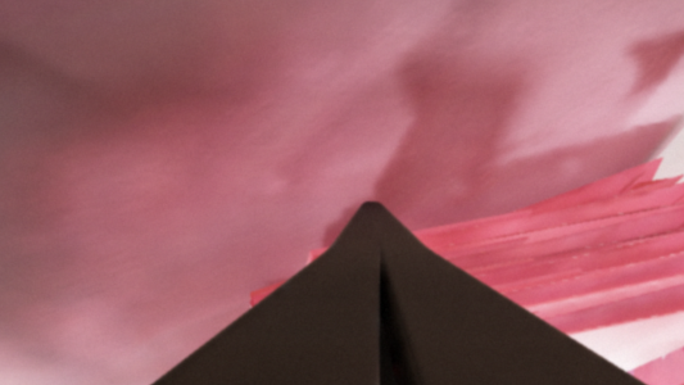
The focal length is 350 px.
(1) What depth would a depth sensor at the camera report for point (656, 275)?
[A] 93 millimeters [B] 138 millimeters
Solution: [A]
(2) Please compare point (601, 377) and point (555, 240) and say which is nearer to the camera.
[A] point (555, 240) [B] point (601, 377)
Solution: [B]
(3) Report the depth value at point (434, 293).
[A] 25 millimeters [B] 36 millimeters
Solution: [B]
